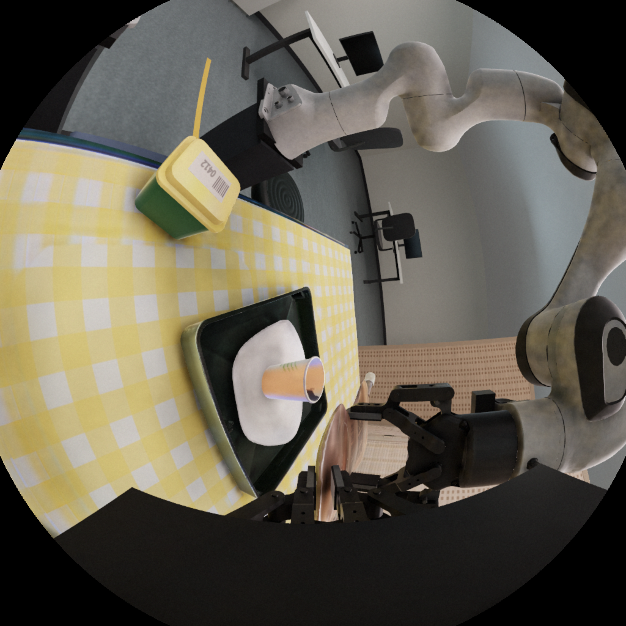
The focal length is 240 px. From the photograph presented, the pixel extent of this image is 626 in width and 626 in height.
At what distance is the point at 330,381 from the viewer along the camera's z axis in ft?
2.023

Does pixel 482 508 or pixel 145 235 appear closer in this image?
pixel 482 508

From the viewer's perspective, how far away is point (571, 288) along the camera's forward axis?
0.178 metres

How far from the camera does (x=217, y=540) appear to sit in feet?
0.071

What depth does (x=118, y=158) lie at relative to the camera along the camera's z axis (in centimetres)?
14.2

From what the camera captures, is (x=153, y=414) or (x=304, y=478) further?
(x=153, y=414)

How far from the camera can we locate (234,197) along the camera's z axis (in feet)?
0.678

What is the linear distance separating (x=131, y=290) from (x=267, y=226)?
0.871 feet

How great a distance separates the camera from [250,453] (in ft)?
0.997

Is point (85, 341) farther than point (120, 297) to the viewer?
No

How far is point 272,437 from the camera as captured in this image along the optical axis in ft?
1.077

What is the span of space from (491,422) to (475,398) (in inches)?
2.73

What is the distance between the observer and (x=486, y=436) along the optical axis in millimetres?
141

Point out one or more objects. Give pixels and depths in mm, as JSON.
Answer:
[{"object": "paper cup", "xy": [293, 375], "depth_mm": 325}]

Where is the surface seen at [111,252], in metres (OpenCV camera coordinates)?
(-0.181, -0.055, 0.154)

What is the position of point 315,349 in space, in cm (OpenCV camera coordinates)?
(0.4, 7.3, 47.2)

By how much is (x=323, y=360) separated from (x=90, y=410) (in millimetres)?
505

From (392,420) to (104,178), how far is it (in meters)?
0.353
